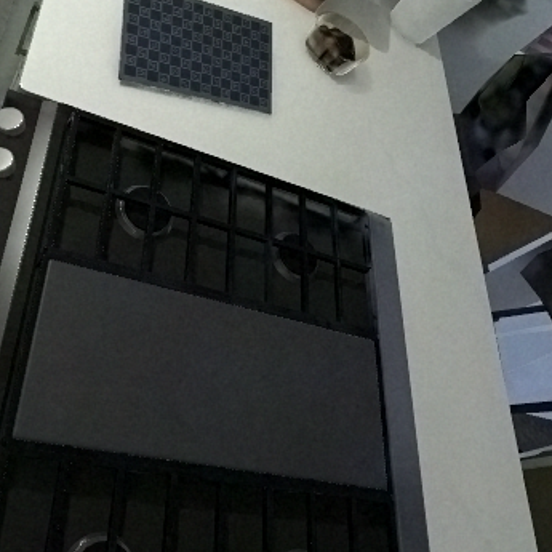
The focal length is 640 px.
Give me the range from the camera to the chequered board @ (197, 55).
About 108.0 cm
Give me the range from the camera to the spot at (218, 356).
About 88.2 cm
Give me the range from the camera to the spot at (319, 256).
About 105.7 cm
Give me the range from the camera to the spot at (248, 293).
About 99.4 cm
Give me the range from the camera to the spot at (266, 370).
About 91.6 cm
Give me the range from the camera to the spot at (389, 324).
About 109.7 cm
